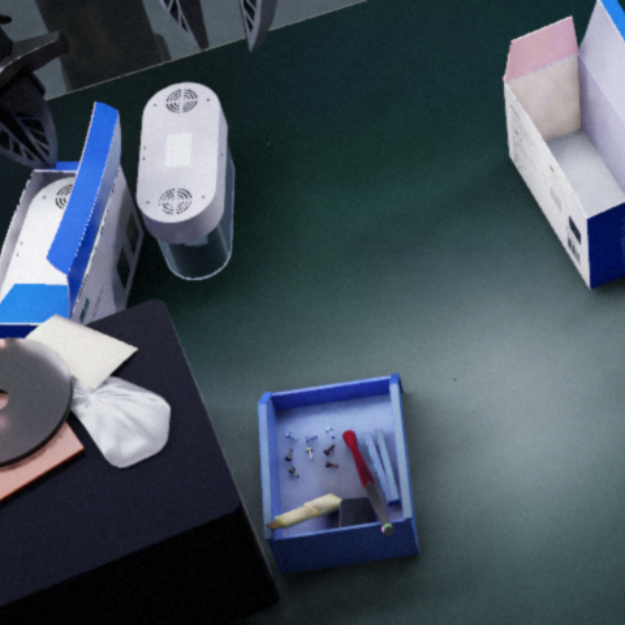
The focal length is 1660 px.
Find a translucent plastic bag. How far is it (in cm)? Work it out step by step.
Location: (141, 423)
Edges: (79, 419), (169, 423)
Size in pixels = sqrt((169 - 79)^2 + (423 - 419)^2) = 90 px
True size: about 6.7 cm
Distance from the camera = focal length * true size / size in pixels = 1660 * 6.7 / 90 = 123.6 cm
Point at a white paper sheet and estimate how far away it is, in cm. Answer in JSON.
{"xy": [98, 353], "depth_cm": 123.5}
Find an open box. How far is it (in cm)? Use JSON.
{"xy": [559, 106], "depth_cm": 149.6}
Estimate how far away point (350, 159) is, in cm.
153.5
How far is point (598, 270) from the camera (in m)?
1.41
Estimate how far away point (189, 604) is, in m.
1.22
